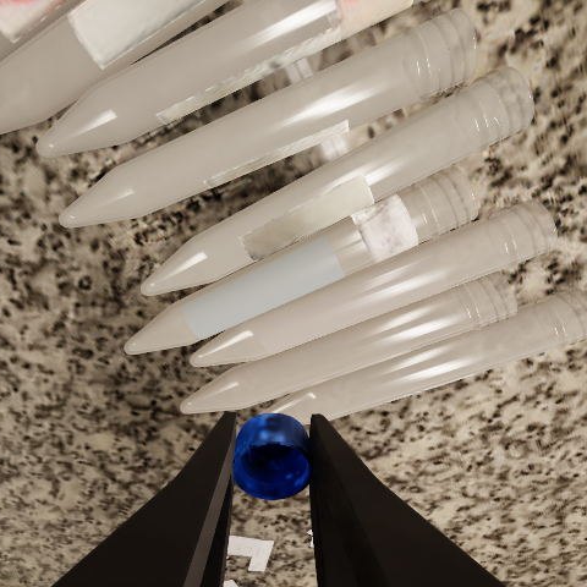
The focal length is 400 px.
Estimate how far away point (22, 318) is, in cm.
14.3
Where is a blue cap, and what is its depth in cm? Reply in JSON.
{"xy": [259, 442], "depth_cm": 9.5}
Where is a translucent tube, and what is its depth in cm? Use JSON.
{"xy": [10, 107], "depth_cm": 10.0}
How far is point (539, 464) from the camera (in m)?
0.173
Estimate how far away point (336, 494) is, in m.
0.072
